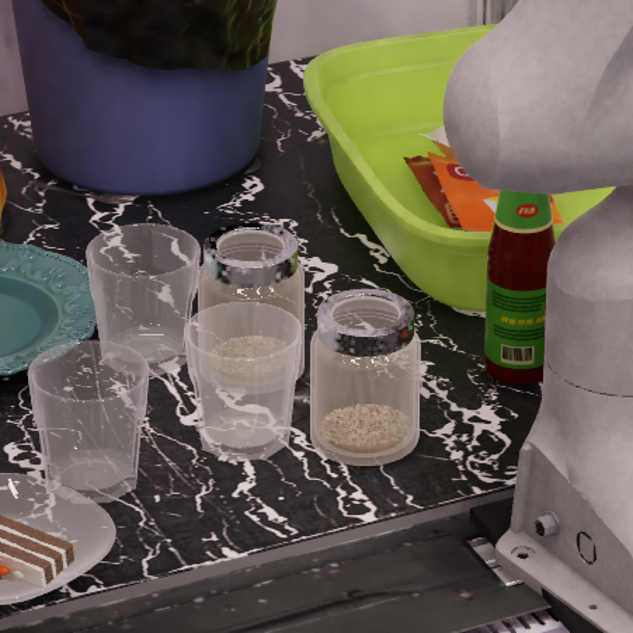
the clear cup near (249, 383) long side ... 0.1 m
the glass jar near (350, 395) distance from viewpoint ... 2.6 m
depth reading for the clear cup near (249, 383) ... 2.6 m
